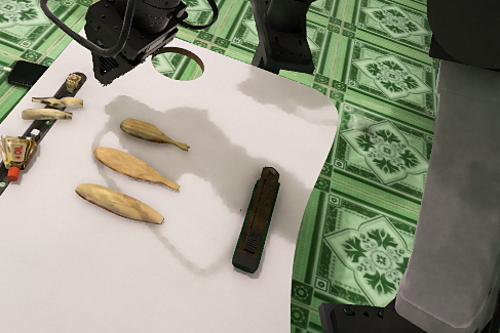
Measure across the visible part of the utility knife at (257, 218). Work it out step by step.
Actual size ≈ 2.8 cm
Endpoints: (245, 215), (269, 222)
Size in the image = √((269 − 245)² + (222 − 215)²) = 25 px
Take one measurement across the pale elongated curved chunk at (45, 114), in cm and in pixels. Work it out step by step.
Actual size ≈ 5.9 cm
Endpoints: (21, 114), (72, 114)
Size in the image = 72 − 21 = 51 px
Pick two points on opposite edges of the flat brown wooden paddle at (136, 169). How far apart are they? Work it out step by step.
Actual size ≈ 10.9 cm
Endpoints: (94, 148), (178, 190)
Size in the image = √((178 − 94)² + (190 − 148)²) = 94 px
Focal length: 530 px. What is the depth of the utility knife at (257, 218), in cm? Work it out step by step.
Distance = focal length × actual size / size in the image = 530 × 2.8 / 25 = 59.4 cm
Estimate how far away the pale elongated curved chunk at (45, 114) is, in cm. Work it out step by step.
Distance = focal length × actual size / size in the image = 530 × 5.9 / 51 = 61.3 cm
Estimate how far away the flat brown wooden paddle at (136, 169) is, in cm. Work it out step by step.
Distance = focal length × actual size / size in the image = 530 × 10.9 / 94 = 61.5 cm
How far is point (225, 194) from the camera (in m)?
0.616
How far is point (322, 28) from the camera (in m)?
1.431
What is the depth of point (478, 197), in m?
0.315
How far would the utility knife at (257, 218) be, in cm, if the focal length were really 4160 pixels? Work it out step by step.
Distance = focal length × actual size / size in the image = 4160 × 2.8 / 25 = 465.9 cm
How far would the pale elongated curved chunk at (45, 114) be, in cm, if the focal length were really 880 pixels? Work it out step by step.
Distance = focal length × actual size / size in the image = 880 × 5.9 / 51 = 101.8 cm
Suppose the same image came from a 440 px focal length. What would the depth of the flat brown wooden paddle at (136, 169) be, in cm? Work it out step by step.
Distance = focal length × actual size / size in the image = 440 × 10.9 / 94 = 51.0 cm
